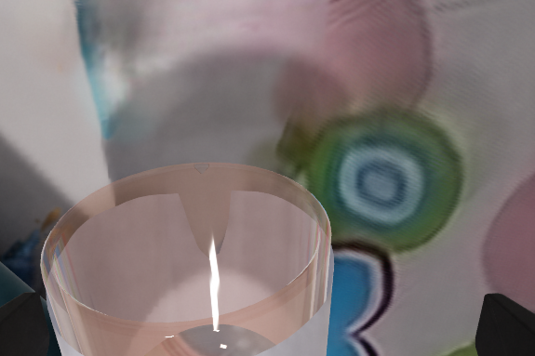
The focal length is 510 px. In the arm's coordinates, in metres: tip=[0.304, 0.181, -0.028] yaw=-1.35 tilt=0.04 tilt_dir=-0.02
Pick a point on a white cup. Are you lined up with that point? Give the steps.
White cup: at (175, 294)
Where the gripper would land: (256, 191)
Error right in the image ≈ -0.027 m
Error up in the image ≈ -0.039 m
Image right, in the arm's axes = (cos(yaw), sin(yaw)) = (cos(-1.35), sin(-1.35)) = (0.219, -0.976)
Image up, in the arm's axes = (-sin(yaw), cos(yaw)) = (0.976, 0.219)
Move = error right × image right + error up × image up = -0.027 × (0.219, -0.976) + (-0.039) × (0.976, 0.219) = (-0.044, 0.018) m
Goal = tip + move = (0.304, 0.181) + (-0.044, 0.018) = (0.260, 0.199) m
Distance to move = √((-0.044)² + 0.018²) = 0.048 m
Lined up (within 0.02 m)? 0.048 ≥ 0.02, so no
